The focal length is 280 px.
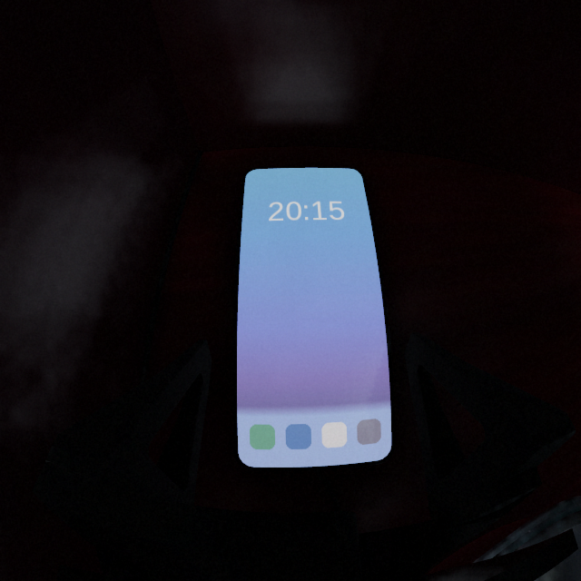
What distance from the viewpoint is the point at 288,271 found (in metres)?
0.14

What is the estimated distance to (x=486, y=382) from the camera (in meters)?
0.07

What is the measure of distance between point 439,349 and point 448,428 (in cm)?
3.4

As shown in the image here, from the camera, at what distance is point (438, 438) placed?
0.09m

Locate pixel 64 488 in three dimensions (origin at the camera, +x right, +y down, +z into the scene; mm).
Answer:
(-48, 42, 36)

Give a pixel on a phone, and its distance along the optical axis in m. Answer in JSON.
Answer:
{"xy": [335, 349], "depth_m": 0.128}

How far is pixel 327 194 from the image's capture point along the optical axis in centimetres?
15.5

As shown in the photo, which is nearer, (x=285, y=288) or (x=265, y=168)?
(x=285, y=288)

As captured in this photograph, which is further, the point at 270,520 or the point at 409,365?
the point at 409,365

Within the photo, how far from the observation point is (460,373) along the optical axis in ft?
0.25

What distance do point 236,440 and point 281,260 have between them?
0.09 meters

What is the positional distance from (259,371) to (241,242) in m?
0.07

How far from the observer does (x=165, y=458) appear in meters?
0.09

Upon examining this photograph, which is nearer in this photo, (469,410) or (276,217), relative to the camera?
(469,410)

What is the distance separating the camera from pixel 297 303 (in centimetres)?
13.5

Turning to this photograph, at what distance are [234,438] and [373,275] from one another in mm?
104

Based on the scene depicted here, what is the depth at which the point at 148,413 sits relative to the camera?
0.209 feet

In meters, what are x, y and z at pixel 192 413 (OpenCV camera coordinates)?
(-0.039, 0.048, 0.099)
